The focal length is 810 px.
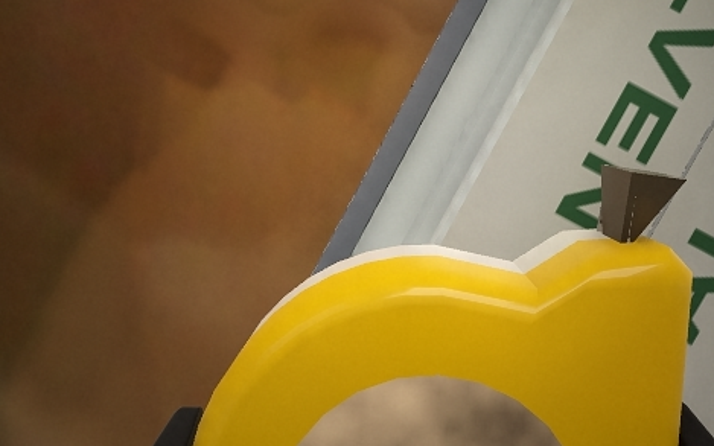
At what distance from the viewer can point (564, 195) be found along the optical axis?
0.170 meters

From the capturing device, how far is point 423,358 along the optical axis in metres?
0.096

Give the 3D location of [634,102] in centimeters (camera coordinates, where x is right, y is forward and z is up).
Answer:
(5.8, 16.7, 2.5)

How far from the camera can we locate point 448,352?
0.096 metres

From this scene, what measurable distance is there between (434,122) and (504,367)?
0.110 metres

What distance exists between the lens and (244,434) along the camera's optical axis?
98 millimetres

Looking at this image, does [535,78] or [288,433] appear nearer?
[288,433]

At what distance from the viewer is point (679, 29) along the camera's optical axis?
16.5 cm

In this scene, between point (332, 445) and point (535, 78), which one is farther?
point (535, 78)

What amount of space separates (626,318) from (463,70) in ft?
0.368

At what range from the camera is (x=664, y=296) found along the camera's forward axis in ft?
0.308

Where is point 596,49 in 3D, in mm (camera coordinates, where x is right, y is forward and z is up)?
(50, 166, 36)

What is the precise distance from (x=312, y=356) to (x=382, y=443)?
13mm

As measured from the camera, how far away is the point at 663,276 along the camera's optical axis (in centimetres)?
9.4

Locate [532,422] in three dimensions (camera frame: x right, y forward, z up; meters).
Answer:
(0.021, 0.096, -0.024)

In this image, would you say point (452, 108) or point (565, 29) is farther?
point (452, 108)

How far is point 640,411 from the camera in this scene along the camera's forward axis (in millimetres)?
96

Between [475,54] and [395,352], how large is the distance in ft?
0.382

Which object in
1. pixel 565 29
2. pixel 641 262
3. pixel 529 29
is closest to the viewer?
pixel 641 262

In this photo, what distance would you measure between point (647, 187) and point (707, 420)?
0.317 feet

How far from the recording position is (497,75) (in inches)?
7.61

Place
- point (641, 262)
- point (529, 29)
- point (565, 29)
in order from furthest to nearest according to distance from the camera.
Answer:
point (529, 29), point (565, 29), point (641, 262)

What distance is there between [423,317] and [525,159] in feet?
0.274
